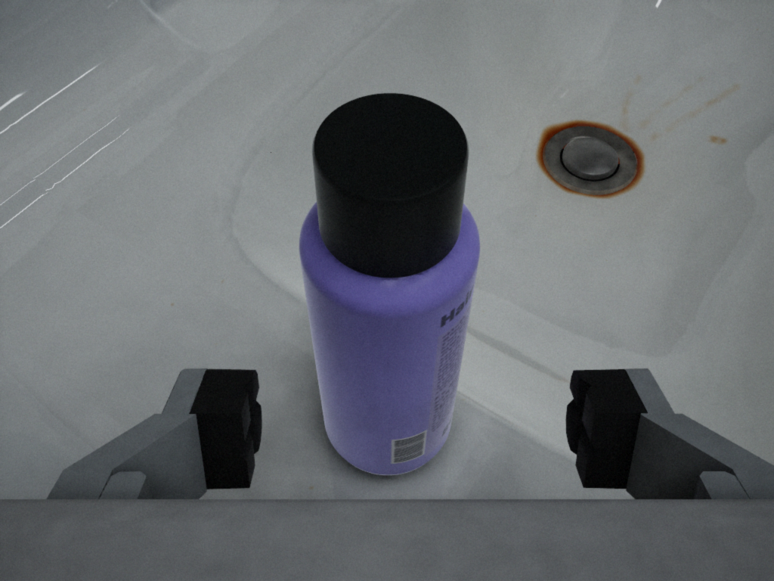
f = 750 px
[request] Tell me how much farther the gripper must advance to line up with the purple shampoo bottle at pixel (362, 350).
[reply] 15 millimeters
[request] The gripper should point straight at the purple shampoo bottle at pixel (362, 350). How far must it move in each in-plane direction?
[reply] left 11 millimeters, up 1 millimeter
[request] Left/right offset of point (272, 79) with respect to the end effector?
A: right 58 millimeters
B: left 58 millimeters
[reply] B
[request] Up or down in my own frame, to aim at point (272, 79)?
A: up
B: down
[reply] A
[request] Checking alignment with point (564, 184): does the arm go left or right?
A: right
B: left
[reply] A
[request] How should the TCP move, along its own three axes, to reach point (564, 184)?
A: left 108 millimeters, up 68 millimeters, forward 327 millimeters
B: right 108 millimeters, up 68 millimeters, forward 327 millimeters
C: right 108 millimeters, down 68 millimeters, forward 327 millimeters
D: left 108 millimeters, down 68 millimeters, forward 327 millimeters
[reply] C
